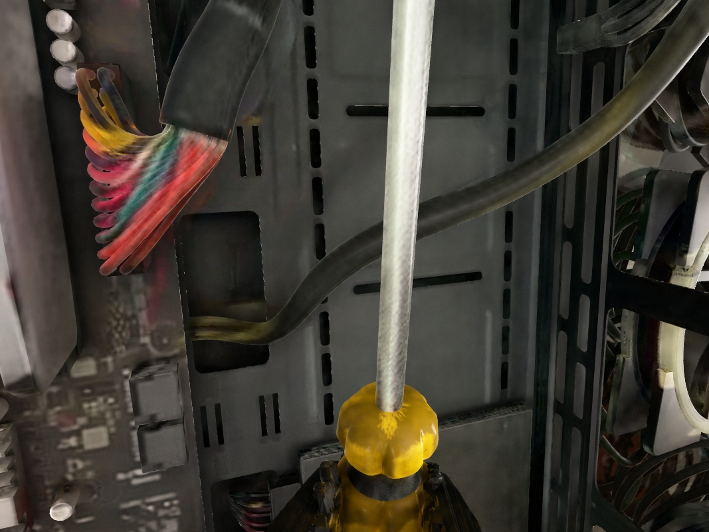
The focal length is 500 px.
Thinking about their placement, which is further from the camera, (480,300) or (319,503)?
(480,300)

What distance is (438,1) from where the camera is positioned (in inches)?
6.73

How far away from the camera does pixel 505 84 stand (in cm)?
18.4

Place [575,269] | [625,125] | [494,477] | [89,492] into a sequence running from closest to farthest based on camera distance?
[625,125] → [89,492] → [575,269] → [494,477]

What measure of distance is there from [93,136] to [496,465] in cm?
18.9

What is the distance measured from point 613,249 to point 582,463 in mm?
102

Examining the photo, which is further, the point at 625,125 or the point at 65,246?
the point at 65,246

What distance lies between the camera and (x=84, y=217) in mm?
147

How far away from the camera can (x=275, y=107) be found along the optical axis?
0.532 feet

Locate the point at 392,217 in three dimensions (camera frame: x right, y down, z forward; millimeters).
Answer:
(5, -6, 62)

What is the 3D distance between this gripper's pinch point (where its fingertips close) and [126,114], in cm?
9.2

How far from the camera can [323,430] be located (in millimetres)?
189

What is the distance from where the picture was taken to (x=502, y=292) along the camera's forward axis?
7.91 inches

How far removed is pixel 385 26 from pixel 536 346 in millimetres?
151

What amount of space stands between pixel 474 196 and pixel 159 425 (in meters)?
0.12

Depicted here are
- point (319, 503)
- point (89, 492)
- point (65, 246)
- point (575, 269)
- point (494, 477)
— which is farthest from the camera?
point (494, 477)

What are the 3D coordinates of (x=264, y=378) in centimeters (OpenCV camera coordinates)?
(-3.2, 4.0, 17.9)

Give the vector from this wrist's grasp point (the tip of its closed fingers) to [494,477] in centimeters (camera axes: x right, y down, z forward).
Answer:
(5.4, 4.7, 11.5)

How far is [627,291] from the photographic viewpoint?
0.16 m

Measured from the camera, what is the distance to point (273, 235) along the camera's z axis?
0.557 feet

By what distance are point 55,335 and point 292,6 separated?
4.60 inches

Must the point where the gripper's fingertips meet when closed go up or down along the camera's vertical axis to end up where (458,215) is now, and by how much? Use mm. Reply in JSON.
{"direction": "up", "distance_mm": 55}

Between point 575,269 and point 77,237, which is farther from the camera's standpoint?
point 575,269

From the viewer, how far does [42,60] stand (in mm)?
137

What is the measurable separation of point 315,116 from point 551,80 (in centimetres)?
10.2

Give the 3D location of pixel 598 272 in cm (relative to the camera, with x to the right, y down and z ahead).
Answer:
(8.6, 0.2, 17.1)

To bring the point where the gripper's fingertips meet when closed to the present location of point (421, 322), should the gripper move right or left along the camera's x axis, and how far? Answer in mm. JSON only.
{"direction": "right", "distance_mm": 21}
